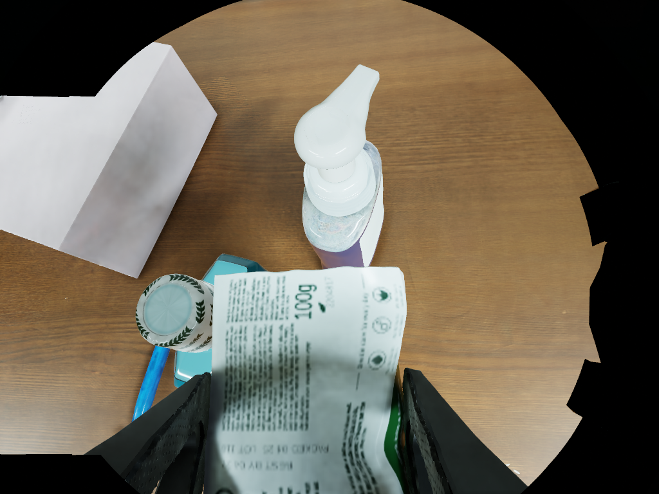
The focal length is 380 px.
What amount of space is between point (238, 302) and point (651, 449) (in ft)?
0.330

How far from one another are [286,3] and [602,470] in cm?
51.9

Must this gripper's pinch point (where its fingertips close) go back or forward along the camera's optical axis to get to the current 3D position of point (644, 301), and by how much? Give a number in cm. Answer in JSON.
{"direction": "back", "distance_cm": 9.2}

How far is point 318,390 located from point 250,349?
21 millimetres

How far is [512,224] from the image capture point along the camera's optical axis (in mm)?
323

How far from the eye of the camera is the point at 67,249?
27.7cm

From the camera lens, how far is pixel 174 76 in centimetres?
32.8

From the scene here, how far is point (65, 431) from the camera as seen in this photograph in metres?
0.323

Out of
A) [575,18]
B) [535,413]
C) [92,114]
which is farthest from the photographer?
[92,114]

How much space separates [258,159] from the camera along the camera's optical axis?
379mm

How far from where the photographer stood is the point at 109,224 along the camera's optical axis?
1.006 ft

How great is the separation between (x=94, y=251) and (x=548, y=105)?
41.8 cm

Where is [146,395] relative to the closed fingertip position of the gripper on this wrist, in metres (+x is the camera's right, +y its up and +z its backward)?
(-0.141, -0.077, -0.197)

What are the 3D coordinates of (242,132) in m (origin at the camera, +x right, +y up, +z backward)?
(-0.090, 0.119, -0.392)

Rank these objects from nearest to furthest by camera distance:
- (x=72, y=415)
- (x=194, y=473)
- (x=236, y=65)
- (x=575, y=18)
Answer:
(x=575, y=18)
(x=194, y=473)
(x=72, y=415)
(x=236, y=65)

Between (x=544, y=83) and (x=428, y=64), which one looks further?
(x=428, y=64)

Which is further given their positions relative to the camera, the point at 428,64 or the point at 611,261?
the point at 428,64

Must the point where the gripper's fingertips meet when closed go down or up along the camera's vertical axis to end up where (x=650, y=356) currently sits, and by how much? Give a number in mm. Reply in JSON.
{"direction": "up", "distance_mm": 39}

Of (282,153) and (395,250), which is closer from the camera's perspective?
(395,250)

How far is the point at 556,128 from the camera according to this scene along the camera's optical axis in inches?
13.56

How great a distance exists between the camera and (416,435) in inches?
3.37

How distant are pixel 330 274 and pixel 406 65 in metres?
0.353

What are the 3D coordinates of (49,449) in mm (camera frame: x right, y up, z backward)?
(-237, -172, -320)

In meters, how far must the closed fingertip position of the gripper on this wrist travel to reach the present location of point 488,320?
0.238

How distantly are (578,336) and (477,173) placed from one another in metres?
0.155

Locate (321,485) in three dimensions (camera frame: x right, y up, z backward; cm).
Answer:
(-0.2, -5.6, -8.8)

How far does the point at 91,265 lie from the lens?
0.369m
